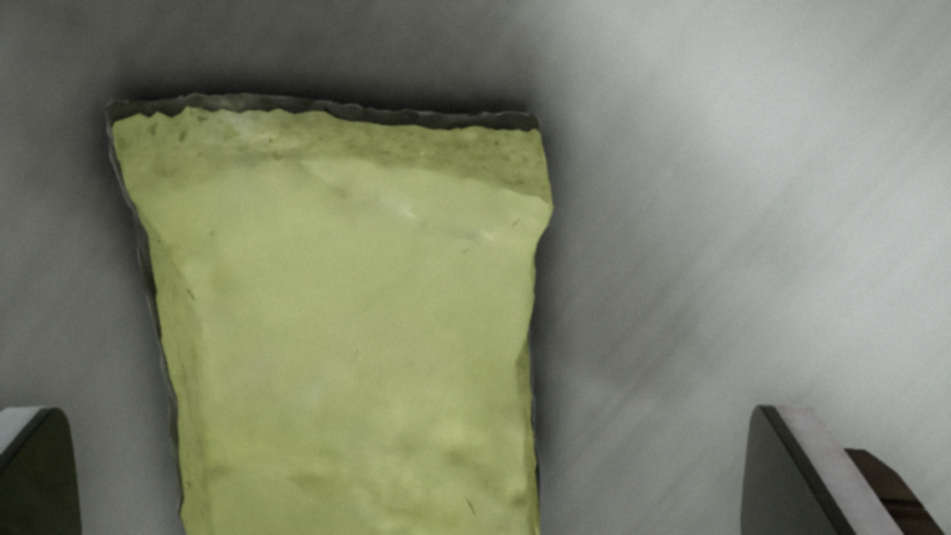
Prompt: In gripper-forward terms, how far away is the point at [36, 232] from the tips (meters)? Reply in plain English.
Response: 0.012 m in the pointing direction.

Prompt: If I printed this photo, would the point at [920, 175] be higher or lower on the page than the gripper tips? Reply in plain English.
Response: The point at [920, 175] is higher in the photo.

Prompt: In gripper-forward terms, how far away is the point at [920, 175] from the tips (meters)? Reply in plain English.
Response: 0.013 m in the pointing direction.

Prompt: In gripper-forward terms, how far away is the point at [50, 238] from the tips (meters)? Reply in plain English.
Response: 0.012 m in the pointing direction.

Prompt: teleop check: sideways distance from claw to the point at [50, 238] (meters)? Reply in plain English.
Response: Maybe 0.053 m left.

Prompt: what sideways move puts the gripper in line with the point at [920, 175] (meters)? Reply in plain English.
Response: My estimate is 0.070 m right.

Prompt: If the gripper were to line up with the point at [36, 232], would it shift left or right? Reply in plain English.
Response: That's left.

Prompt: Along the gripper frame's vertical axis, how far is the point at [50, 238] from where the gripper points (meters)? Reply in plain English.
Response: Move 0.024 m up.

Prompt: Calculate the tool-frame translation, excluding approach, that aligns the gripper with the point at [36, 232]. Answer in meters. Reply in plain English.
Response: Go 0.054 m left and 0.025 m up.

